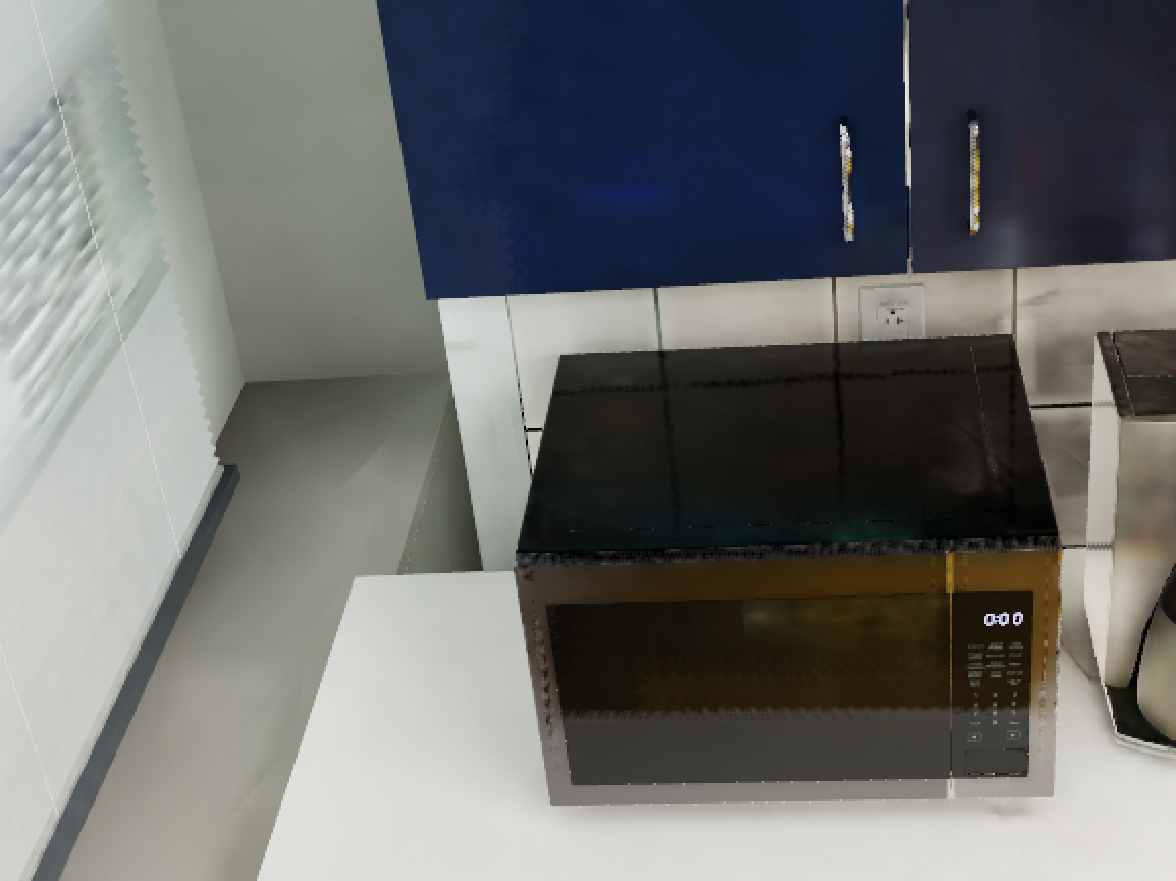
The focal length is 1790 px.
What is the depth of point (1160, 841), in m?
1.753
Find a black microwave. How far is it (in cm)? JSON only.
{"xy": [877, 539], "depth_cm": 166.8}
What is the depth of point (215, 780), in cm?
215.2
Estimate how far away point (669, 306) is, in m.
2.045
